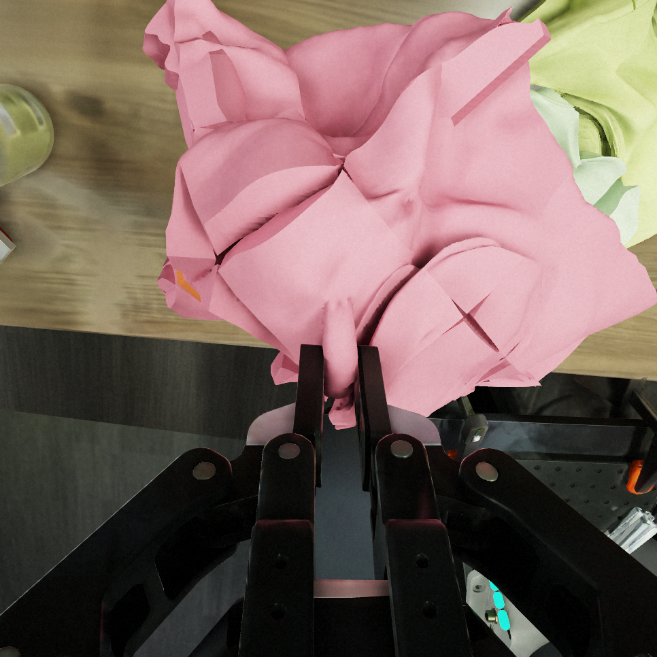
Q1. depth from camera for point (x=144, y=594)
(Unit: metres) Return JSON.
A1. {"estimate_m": 0.112}

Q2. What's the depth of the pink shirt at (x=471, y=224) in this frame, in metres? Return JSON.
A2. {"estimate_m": 0.172}

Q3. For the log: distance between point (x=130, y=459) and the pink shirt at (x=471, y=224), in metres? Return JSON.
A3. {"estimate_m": 1.627}

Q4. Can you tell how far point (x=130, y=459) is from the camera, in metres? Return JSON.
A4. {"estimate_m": 1.615}

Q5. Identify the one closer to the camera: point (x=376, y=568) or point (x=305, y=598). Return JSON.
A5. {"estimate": "point (x=305, y=598)"}

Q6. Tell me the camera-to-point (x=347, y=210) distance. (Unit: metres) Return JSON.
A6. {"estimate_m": 0.155}

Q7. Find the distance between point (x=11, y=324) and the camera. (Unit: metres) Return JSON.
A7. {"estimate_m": 0.622}

